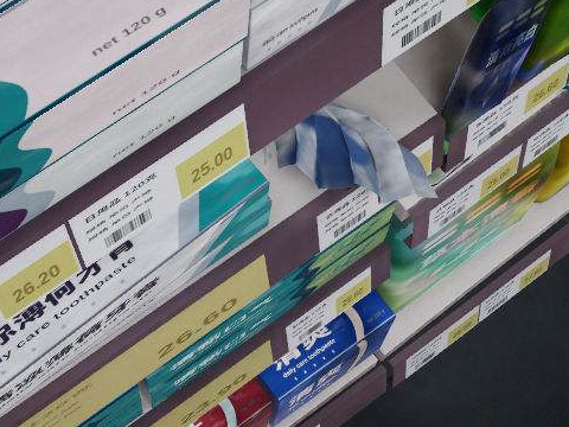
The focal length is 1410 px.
From the viewpoint, point (442,368) is farther than point (372,122) by approximately 68cm.
A string stretched from point (442,368) to the dark blue pack at (522,14) would measure 79cm.
Measured from the camera, the closer of point (7,120) and point (165,280) is point (7,120).
